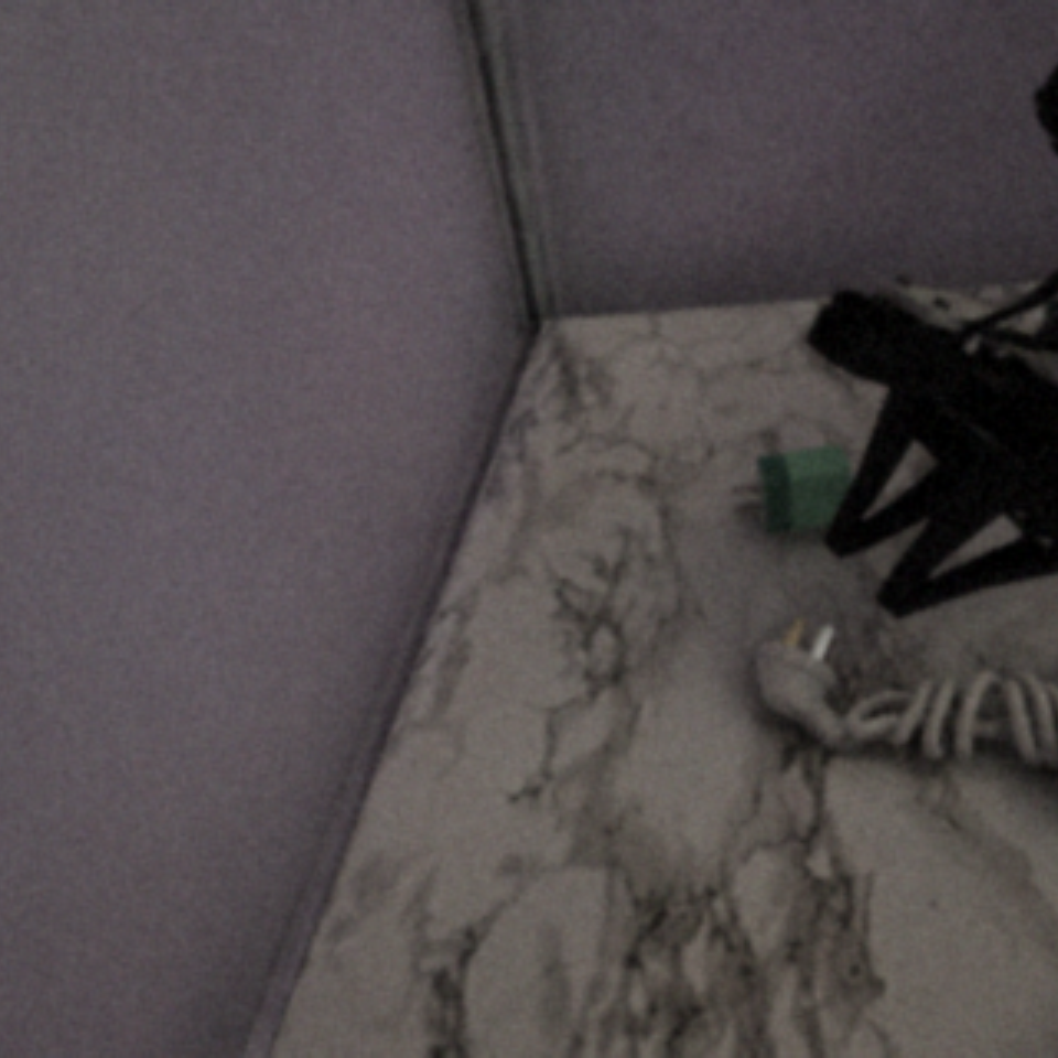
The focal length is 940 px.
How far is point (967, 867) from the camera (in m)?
0.364
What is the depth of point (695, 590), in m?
0.510
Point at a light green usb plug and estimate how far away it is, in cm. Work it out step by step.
Position in the image: (785, 497)
Endpoints: (787, 453), (799, 532)
Size in pixels = √((799 - 787)² + (532 - 453)²) = 80 px
Physical size ≈ 4.5 cm
Depth = focal length · physical size / size in pixels = 940 · 4.5 / 80 = 52.9 cm
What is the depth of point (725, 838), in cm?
39.4
